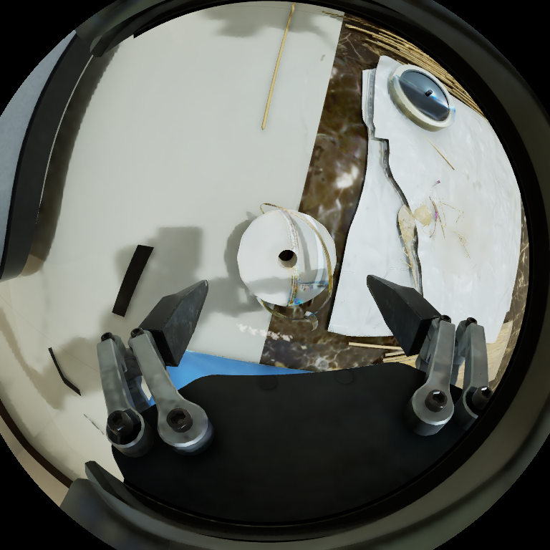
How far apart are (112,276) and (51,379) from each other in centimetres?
41.0

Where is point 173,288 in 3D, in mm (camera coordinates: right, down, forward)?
(-110, 15, 220)

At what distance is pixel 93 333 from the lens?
0.779 feet

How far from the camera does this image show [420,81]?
143mm

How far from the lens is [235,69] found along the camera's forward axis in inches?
6.54

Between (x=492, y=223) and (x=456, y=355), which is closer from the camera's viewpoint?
(x=456, y=355)

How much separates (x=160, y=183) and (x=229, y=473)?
24.3 cm

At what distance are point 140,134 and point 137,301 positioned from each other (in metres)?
0.198

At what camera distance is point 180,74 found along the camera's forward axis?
165mm

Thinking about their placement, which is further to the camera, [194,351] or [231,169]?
[194,351]

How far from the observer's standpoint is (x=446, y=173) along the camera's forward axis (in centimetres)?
18.2

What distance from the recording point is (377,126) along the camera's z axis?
6.71 inches

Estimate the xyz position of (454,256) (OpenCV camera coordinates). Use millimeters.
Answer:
(219, -23, 203)

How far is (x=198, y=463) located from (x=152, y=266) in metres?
0.226

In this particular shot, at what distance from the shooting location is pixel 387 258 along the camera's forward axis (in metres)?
0.206

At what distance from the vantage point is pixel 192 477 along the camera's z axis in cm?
2.7

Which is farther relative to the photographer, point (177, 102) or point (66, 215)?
point (66, 215)

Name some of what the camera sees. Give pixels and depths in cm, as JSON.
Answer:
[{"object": "white crumpled sheet", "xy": [492, 228], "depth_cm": 19.3}, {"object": "bamboo stick", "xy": [269, 95], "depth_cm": 17.2}, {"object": "black strip", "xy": [120, 304], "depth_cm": 22.3}, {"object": "pale yellow plant scrap", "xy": [425, 216], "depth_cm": 18.9}]
